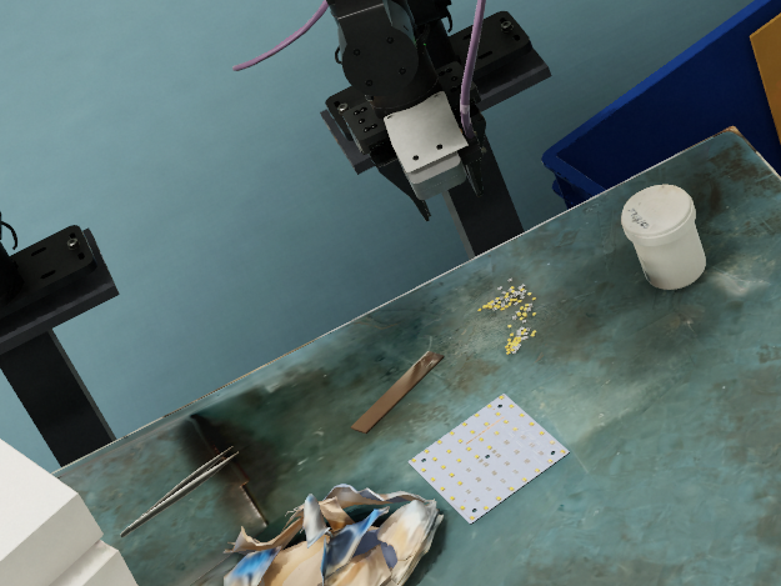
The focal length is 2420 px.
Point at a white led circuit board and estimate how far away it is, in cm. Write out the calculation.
Location: (457, 452)
Endpoints: (439, 493), (537, 422)
Size in pixels = √((537 − 439)² + (493 − 422)²) = 121 px
Physical size ≈ 10.1 cm
Distance = focal length × physical size / size in pixels = 2420 × 10.1 / 121 = 202.0 cm
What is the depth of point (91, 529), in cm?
181.0
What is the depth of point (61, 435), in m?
2.364
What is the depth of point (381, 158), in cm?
189.8
